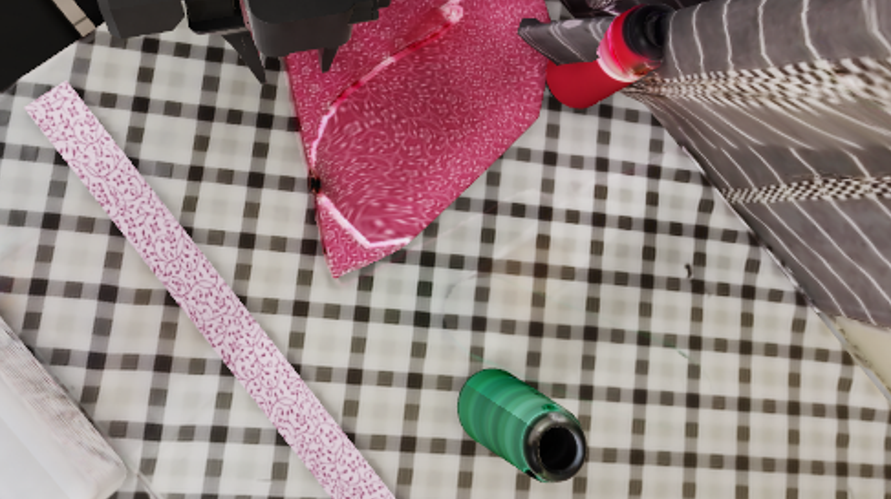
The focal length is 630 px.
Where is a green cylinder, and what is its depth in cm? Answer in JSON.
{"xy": [531, 441], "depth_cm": 32.4}
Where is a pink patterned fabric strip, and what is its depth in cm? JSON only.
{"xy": [348, 479], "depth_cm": 41.0}
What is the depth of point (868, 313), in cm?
43.5
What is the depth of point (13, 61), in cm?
72.4
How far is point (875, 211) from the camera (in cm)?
37.9
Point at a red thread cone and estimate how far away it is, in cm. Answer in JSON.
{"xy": [571, 88], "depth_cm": 44.4}
